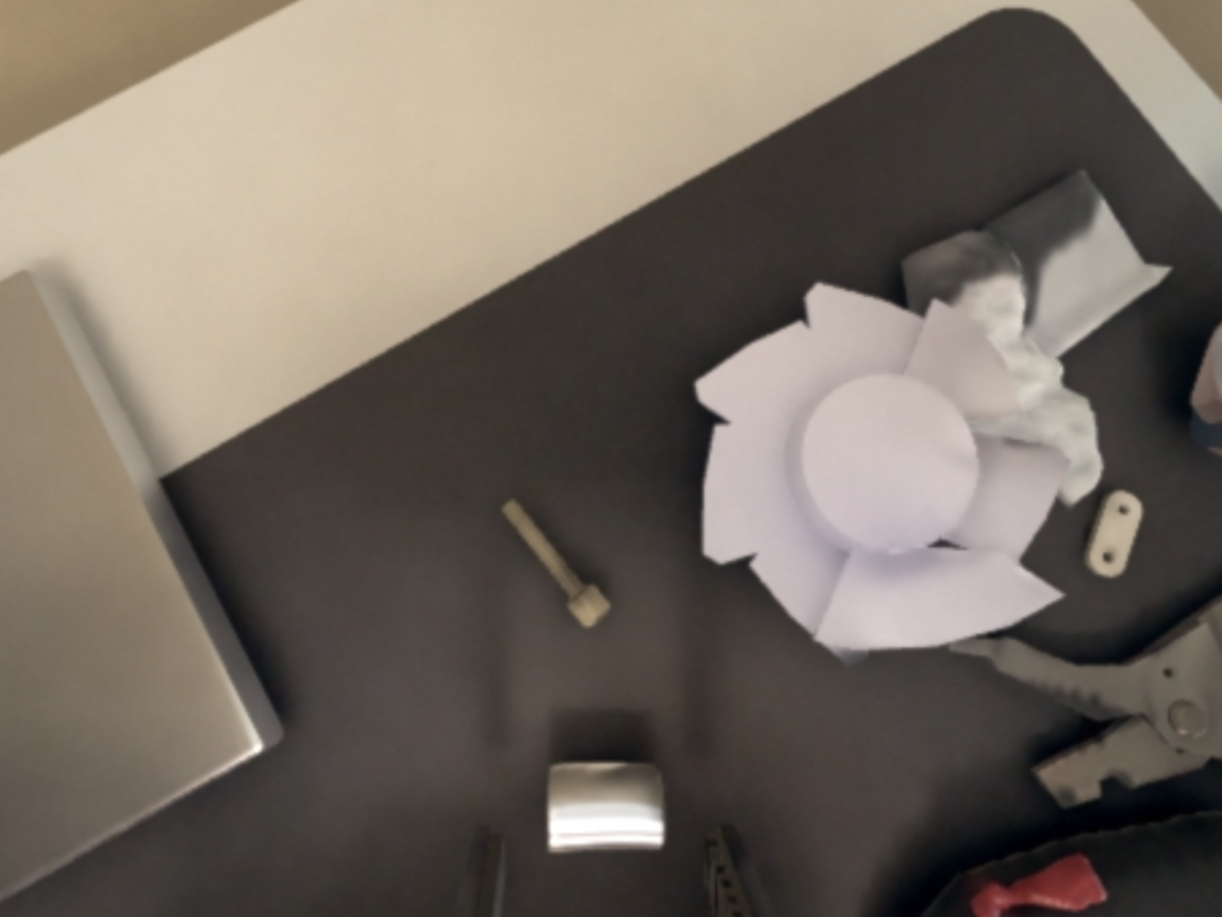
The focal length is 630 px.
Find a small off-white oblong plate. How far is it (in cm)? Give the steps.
Location: (1118, 535)
Endpoints: (1099, 574), (1126, 493)
Size in the image = sqrt((1126 - 1099)^2 + (574 - 493)^2) = 85 px
True size ≈ 2.5 cm
Distance = focal length * true size / size in the image = 630 * 2.5 / 85 = 18.5 cm
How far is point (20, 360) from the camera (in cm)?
17.6
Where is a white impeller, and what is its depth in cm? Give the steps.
Location: (878, 465)
Endpoints: (774, 332), (969, 636)
Size in the image = sqrt((969 - 774)^2 + (636 - 332)^2) = 361 px
True size ≈ 8.9 cm
Distance = focal length * true size / size in the image = 630 * 8.9 / 361 = 15.5 cm
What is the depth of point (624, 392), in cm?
18.9
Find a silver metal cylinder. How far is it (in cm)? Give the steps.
Location: (629, 791)
Endpoints: (547, 807), (663, 807)
Size in the image = 663 - 547 = 116 px
True size ≈ 2.8 cm
Distance = focal length * true size / size in the image = 630 * 2.8 / 116 = 15.2 cm
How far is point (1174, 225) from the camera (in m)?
0.20
